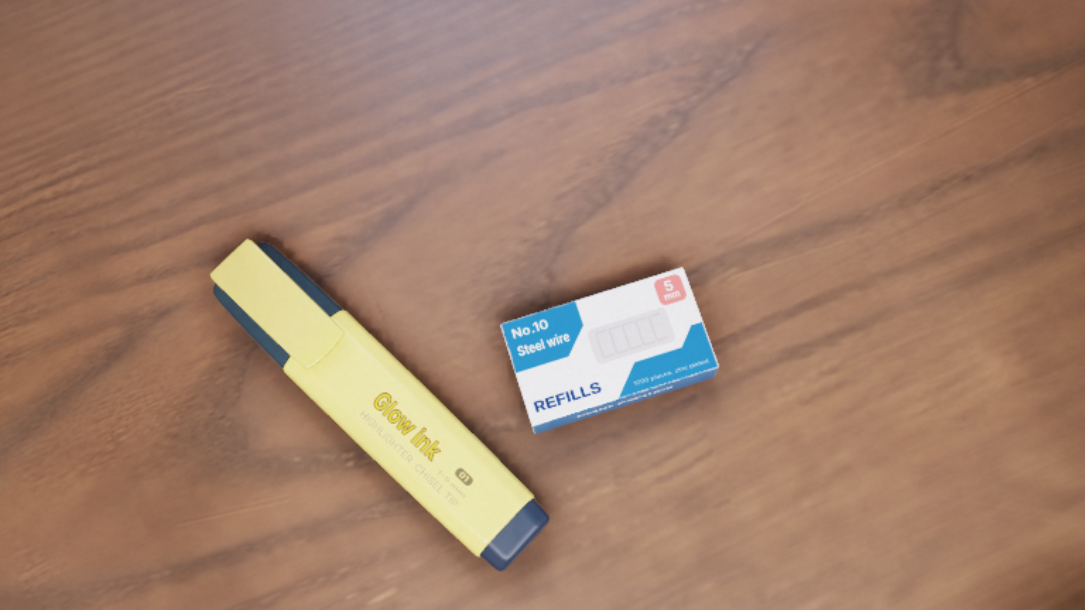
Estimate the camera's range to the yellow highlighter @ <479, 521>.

29.8 cm

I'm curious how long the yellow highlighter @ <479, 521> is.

7.5 cm

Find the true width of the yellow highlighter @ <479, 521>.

2.3 cm

